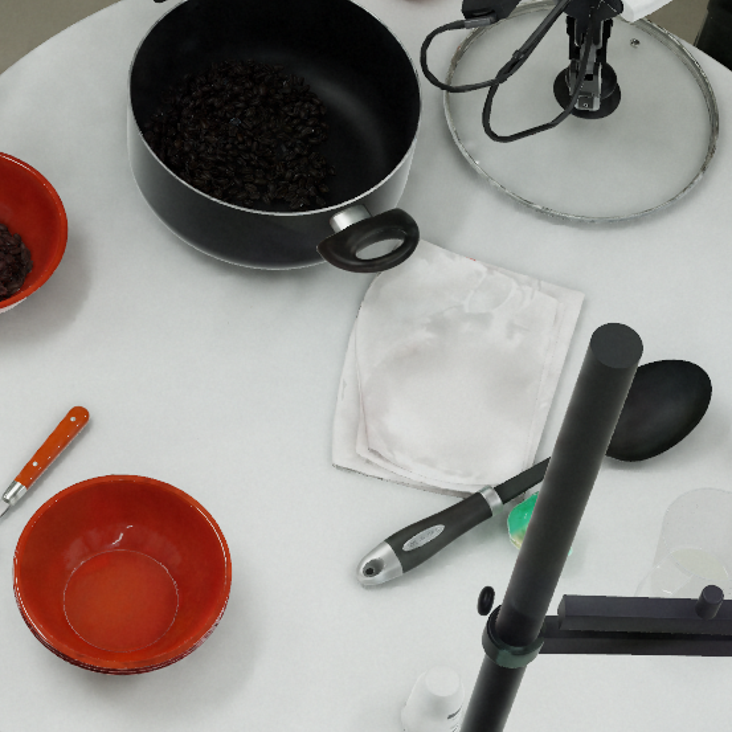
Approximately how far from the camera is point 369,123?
2303mm

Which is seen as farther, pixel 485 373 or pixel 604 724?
pixel 485 373

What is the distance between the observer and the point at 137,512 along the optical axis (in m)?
2.046

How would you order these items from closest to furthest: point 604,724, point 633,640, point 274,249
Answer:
1. point 633,640
2. point 604,724
3. point 274,249

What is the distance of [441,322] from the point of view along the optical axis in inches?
86.73

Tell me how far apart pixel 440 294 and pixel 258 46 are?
0.943 ft

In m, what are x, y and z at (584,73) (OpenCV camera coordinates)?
(0.178, -0.239, 2.152)

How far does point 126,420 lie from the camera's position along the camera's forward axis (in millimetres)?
2131

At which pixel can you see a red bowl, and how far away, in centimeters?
(99, 571), 204.1 centimeters

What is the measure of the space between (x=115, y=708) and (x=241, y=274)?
0.408 m

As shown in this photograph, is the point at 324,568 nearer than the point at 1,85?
Yes

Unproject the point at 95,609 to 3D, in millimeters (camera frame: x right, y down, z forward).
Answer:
(-206, 186, 2024)

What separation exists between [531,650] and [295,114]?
79.2cm

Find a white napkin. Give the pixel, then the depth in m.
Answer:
(418,330), 2.197 m

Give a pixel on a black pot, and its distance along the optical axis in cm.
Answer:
(272, 23), 229.4 cm

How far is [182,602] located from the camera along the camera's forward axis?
6.668ft

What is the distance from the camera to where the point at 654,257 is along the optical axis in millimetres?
2271

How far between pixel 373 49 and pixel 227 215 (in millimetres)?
233

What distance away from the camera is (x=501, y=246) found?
2260 mm

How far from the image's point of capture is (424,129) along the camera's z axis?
2317mm
